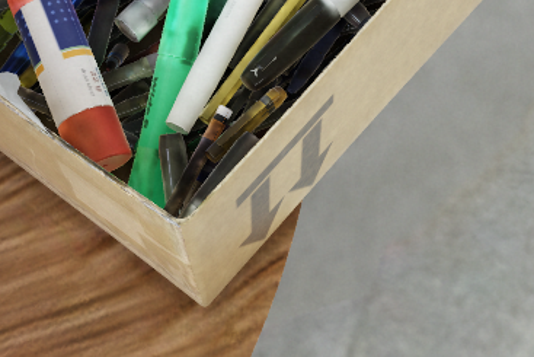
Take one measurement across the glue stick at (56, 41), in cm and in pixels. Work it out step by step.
Actual size ≈ 2.6 cm
Edges: (27, 53), (82, 31)
Apparent size = sqrt((82 - 27)^2 + (53 - 31)^2) = 59 px
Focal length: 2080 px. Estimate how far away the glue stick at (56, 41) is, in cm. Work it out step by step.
Depth = focal length * actual size / apparent size = 2080 * 2.6 / 59 = 91.7 cm
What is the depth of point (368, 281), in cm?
144.0
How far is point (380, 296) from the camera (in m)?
1.44
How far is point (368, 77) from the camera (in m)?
0.94
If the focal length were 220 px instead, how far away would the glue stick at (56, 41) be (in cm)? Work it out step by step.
Depth = focal length * actual size / apparent size = 220 * 2.6 / 59 = 9.7 cm
